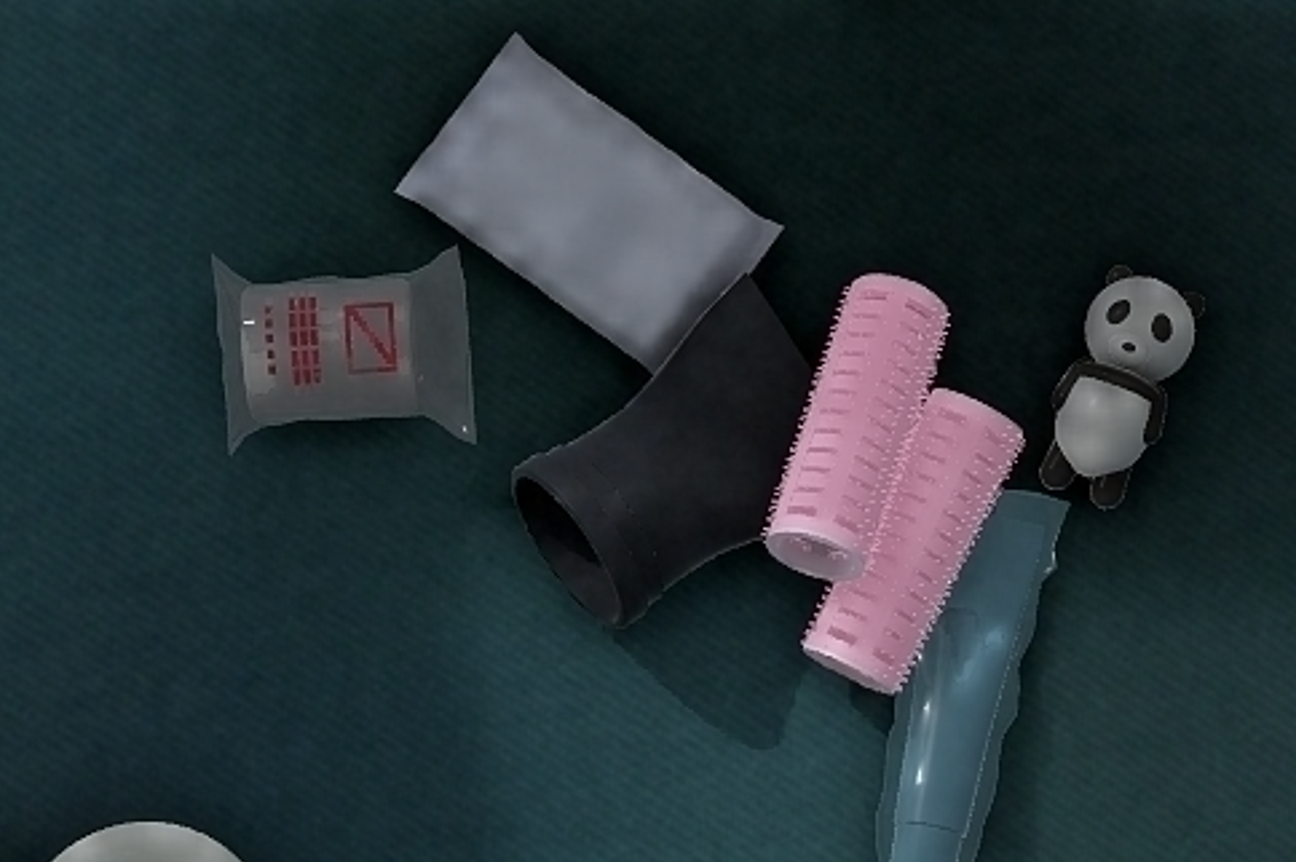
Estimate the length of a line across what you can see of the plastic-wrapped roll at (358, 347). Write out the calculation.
Real size ≈ 6.2 cm
Edge pixels: (222, 354), (468, 343)
Apparent size = √((468 - 222)² + (354 - 343)²) = 246 px
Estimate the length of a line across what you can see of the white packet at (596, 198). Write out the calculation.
Real size ≈ 5.0 cm
Edge pixels: (535, 283), (645, 132)
Apparent size = √((645 - 535)² + (283 - 132)²) = 187 px
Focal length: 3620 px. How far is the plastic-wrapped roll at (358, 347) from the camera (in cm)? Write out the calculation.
Distance = focal length × real size / apparent size = 3620 × 6.2 / 246 = 91.2 cm
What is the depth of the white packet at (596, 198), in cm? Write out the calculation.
Distance = focal length × real size / apparent size = 3620 × 5.0 / 187 = 96.8 cm
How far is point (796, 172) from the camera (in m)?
0.980
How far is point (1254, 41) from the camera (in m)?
1.001
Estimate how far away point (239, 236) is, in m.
0.957
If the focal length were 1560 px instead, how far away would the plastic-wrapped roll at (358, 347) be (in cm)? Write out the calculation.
Distance = focal length × real size / apparent size = 1560 × 6.2 / 246 = 39.3 cm
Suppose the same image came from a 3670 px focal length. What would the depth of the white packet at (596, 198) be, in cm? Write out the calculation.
Distance = focal length × real size / apparent size = 3670 × 5.0 / 187 = 98.1 cm
